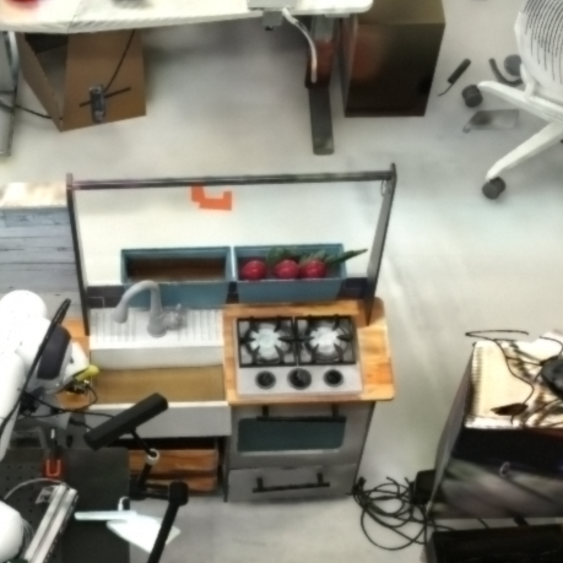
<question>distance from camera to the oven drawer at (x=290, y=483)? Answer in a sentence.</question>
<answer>The oven drawer at (x=290, y=483) is at a depth of 3.17 m.</answer>
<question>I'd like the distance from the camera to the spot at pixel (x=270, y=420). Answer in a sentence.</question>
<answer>The spot at pixel (x=270, y=420) has a depth from the camera of 2.83 m.</answer>
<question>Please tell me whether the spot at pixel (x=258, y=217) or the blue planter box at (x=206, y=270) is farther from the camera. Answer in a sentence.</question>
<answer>When the spot at pixel (x=258, y=217) and the blue planter box at (x=206, y=270) are compared by camera distance, the farther is the spot at pixel (x=258, y=217).</answer>
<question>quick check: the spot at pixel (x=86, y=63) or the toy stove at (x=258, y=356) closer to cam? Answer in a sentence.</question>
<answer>Weighing the spot at pixel (x=86, y=63) against the toy stove at (x=258, y=356) for camera distance, the nearer is the toy stove at (x=258, y=356).</answer>
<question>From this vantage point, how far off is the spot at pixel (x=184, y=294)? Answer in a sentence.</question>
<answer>The z-distance from the camera to the spot at pixel (x=184, y=294) is 2.84 m.</answer>
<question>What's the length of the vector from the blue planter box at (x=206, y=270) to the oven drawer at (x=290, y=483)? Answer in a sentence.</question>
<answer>Taking depth into account, the blue planter box at (x=206, y=270) and the oven drawer at (x=290, y=483) are 0.67 m apart.</answer>
